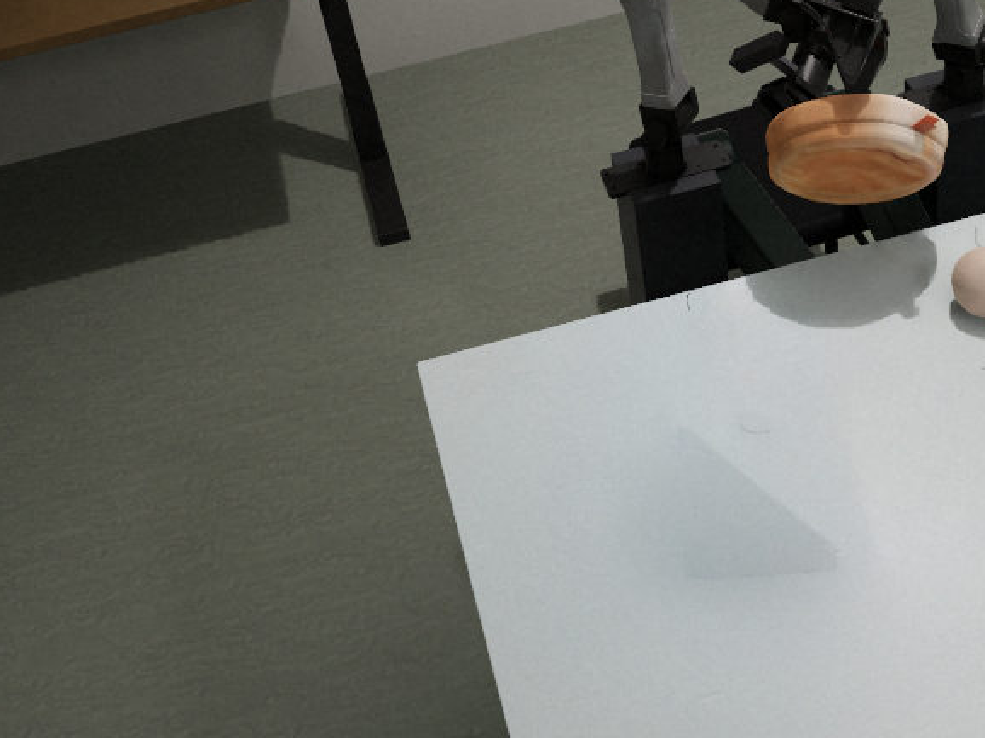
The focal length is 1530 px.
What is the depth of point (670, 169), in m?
2.384
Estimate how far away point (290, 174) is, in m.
3.718
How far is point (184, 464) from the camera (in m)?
3.039
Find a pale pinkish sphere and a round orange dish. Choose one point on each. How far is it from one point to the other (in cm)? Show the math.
Pale pinkish sphere: pixel (982, 295), depth ≈ 189.5 cm
Round orange dish: pixel (810, 152), depth ≈ 190.6 cm
Gap in the image plane ≈ 27.6 cm
Depth gap = 190.6 − 189.5 = 1.1 cm
Total distance = √(gap in the image plane² + depth gap²) = √(27.6² + 1.1²) = 27.6 cm
